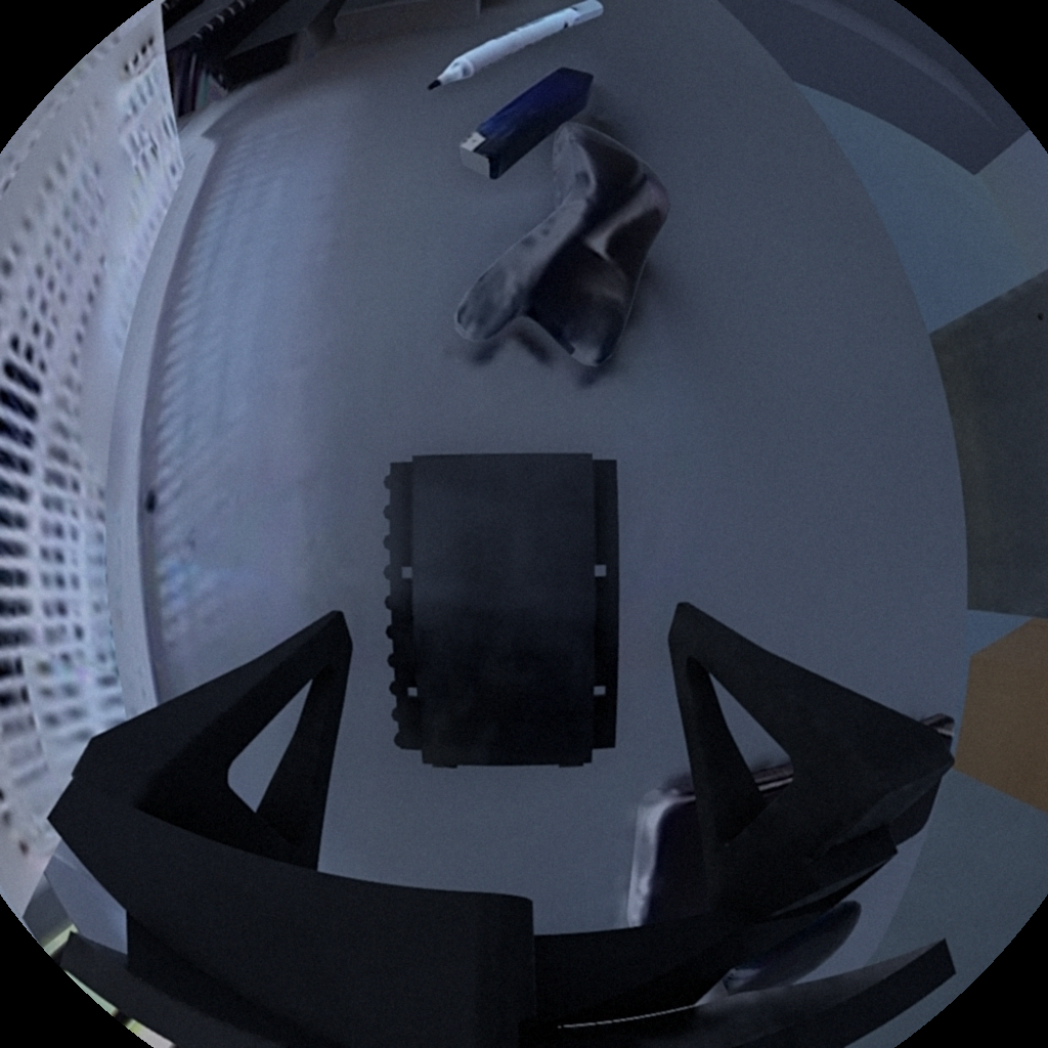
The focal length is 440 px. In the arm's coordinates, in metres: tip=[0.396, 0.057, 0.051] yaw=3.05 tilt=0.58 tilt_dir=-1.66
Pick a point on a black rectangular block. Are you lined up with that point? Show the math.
Black rectangular block: pixel (524, 535)
Going straight down, the gripper lands at: (508, 626)
Gap right in the image ≈ 0.004 m
Gap up in the image ≈ 0.024 m
Image right, in the arm's axes = (cos(yaw), sin(yaw)) = (cos(3.05), sin(3.05)) = (-0.996, 0.091)
Image up, in the arm's axes = (-sin(yaw), cos(yaw)) = (-0.091, -0.996)
Move = gap right × image right + gap up × image up = 0.004 × (-0.996, 0.091) + 0.024 × (-0.091, -0.996) = (-0.006, -0.024) m
New position = tip + move = (0.396, 0.057) + (-0.006, -0.024) = (0.390, 0.033) m
Length of the move = √((-0.006)² + (-0.024)²) = 0.025 m
Lined up (within 0.02 m)? 0.025 ≥ 0.02, so no
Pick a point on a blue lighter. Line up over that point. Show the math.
Blue lighter: pixel (568, 85)
Going straight down, the gripper lands at: (508, 626)
Gap right in the image ≈ 0.025 m
Gap up in the image ≈ 0.225 m
Image right, in the arm's axes = (cos(yaw), sin(yaw)) = (cos(3.05), sin(3.05)) = (-0.996, 0.091)
Image up, in the arm's axes = (-sin(yaw), cos(yaw)) = (-0.091, -0.996)
Move = gap right × image right + gap up × image up = 0.025 × (-0.996, 0.091) + 0.225 × (-0.091, -0.996) = (-0.045, -0.222) m
New position = tip + move = (0.396, 0.057) + (-0.045, -0.222) = (0.351, -0.165) m
Length of the move = √((-0.045)² + (-0.222)²) = 0.227 m
Lined up to begin with (within 0.02 m)? 0.227 ≥ 0.02, so no
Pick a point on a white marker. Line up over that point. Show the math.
White marker: pixel (492, 53)
Going straight down, the gripper lands at: (508, 626)
Gap right in the image ≈ -0.011 m
Gap up in the image ≈ 0.264 m
Image right, in the arm's axes = (cos(yaw), sin(yaw)) = (cos(3.05), sin(3.05)) = (-0.996, 0.091)
Image up, in the arm's axes = (-sin(yaw), cos(yaw)) = (-0.091, -0.996)
Move = gap right × image right + gap up × image up = -0.011 × (-0.996, 0.091) + 0.264 × (-0.091, -0.996) = (-0.013, -0.264) m
New position = tip + move = (0.396, 0.057) + (-0.013, -0.264) = (0.383, -0.207) m
Length of the move = √((-0.013)² + (-0.264)²) = 0.264 m
Lined up to begin with (within 0.02 m)? 0.264 ≥ 0.02, so no
